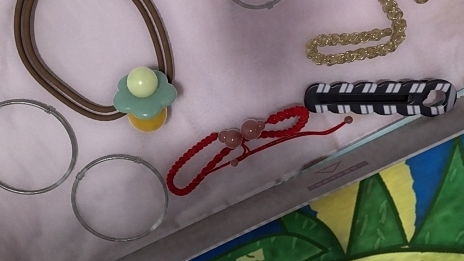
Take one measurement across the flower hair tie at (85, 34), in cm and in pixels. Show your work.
True size ≈ 6.8 cm
Edge pixels: (16, 2), (172, 76)
Size in the image = √((172 − 16)² + (76 − 2)²) = 173 px
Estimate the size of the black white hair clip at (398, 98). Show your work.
True size ≈ 6.0 cm
Edge pixels: (304, 98), (456, 98)
Size in the image = 456 − 304 = 152 px
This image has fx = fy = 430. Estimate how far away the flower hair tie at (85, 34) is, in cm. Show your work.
Depth = focal length × true size ÷ size in the image = 430 × 6.8 ÷ 173 = 16.9 cm
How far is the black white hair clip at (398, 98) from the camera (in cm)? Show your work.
Depth = focal length × true size ÷ size in the image = 430 × 6.0 ÷ 152 = 17.0 cm
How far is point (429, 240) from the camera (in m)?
0.204
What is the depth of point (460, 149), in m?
0.190
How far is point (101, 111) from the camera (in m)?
0.185
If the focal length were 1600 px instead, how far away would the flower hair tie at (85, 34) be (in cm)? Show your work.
Depth = focal length × true size ÷ size in the image = 1600 × 6.8 ÷ 173 = 62.9 cm
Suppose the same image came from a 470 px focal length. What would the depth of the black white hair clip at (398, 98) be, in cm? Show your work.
Depth = focal length × true size ÷ size in the image = 470 × 6.0 ÷ 152 = 18.6 cm
